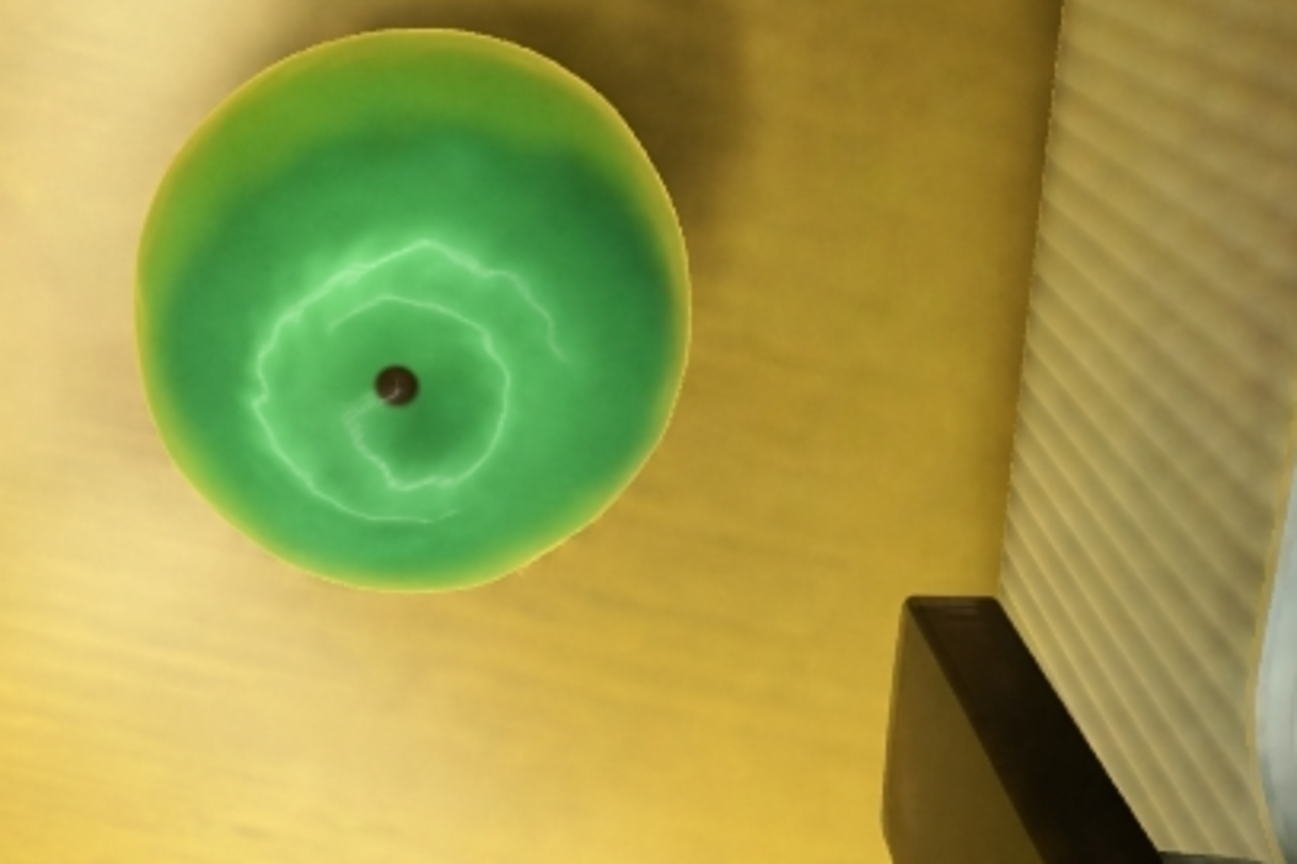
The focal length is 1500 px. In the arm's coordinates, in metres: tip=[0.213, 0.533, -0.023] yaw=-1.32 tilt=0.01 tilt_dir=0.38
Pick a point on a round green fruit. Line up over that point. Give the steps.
Round green fruit: at (390, 371)
Spot straight below the gripper: (399, 363)
Error right in the image ≈ -0.001 m
Error up in the image ≈ -0.001 m
Image right, in the arm's axes = (cos(yaw), sin(yaw)) = (cos(-1.32), sin(-1.32)) = (0.248, -0.969)
Image up, in the arm's axes = (-sin(yaw), cos(yaw)) = (0.969, 0.248)
Move = error right × image right + error up × image up = -0.001 × (0.248, -0.969) + (-0.001) × (0.969, 0.248) = (-0.001, 0.001) m
New position = tip + move = (0.213, 0.533) + (-0.001, 0.001) = (0.212, 0.534) m
Length of the move = √((-0.001)² + 0.001²) = 0.001 m
Already lined up (within 0.02 m)? 0.001 < 0.02, so yes
